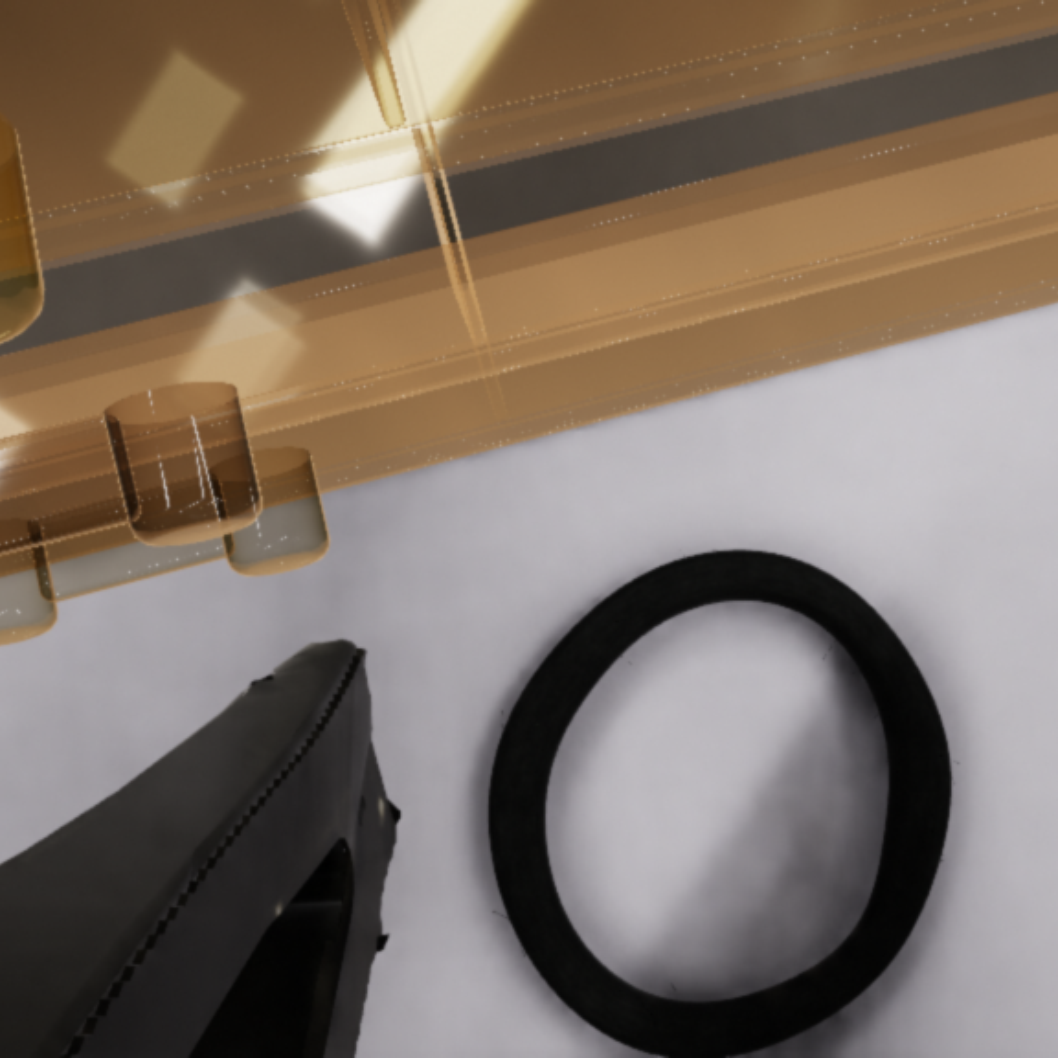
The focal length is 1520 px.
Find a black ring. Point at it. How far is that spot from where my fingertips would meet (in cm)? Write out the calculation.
Where the fingertips would meet: at (788, 715), depth: about 10.7 cm
Black ring: at (844, 612), depth: about 14.8 cm
Forward = object depth - fingertip depth = 14.8 - 10.7 = 4.1 cm
Right of the fingertips: about 0.9 cm
Down from the fingertips: about -0.5 cm
Straight-line distance = sqrt(forward^2 + right^2 + down^2) = sqrt(4.1^2 + 0.9^2 + (-0.5)^2) = 4.2 cm
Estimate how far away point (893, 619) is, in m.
0.16
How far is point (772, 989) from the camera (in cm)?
14.5
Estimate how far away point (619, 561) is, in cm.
15.9
